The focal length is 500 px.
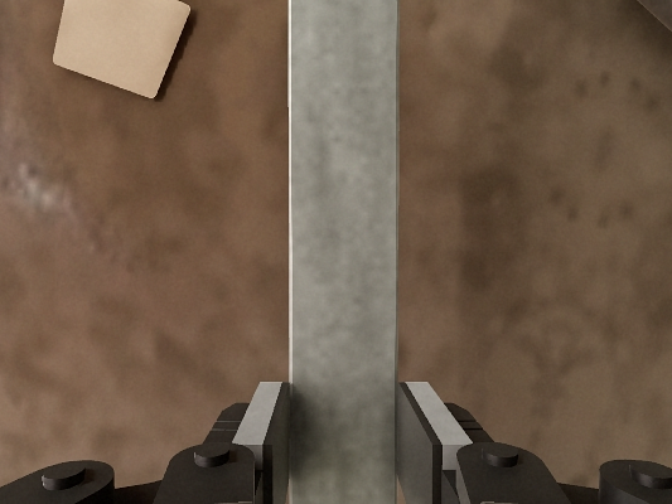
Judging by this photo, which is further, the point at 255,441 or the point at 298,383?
the point at 298,383

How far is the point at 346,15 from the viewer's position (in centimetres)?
10.9

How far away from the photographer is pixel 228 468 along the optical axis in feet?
0.22

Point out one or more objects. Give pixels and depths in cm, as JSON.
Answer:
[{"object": "grey flat steel bar", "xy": [324, 202], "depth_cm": 11.0}]

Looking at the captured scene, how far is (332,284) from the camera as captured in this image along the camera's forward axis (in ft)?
0.36

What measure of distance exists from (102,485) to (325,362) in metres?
0.06

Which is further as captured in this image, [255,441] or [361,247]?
[361,247]

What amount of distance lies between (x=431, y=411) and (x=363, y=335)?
2.4 centimetres

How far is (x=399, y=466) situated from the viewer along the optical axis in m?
0.11

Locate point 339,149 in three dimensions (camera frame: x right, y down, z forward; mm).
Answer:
(1, -23, 110)

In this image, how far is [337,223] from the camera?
110mm

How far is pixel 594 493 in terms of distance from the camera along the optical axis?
2.84 inches

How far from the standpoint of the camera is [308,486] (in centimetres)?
11.2

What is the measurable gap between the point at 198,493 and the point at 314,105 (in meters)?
0.08

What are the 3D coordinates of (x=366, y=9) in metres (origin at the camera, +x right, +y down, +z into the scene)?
(0.007, -0.053, 0.109)

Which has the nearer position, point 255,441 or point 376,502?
point 255,441

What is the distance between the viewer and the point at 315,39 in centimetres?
10.9

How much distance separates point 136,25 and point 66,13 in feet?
0.08
